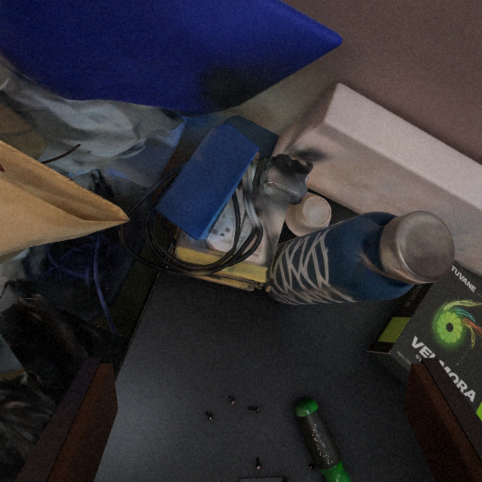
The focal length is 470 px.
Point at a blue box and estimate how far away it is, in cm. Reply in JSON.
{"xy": [225, 166], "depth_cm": 45.7}
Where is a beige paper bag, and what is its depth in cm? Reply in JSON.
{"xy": [33, 189], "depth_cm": 40.4}
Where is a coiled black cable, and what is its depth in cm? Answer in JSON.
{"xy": [185, 266], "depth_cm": 48.5}
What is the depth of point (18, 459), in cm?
69.6
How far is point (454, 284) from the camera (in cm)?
58.8
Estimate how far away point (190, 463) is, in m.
0.50
